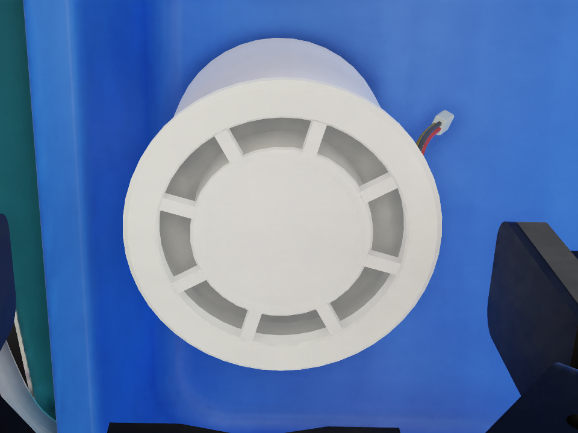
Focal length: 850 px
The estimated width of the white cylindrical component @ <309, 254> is 56 mm.
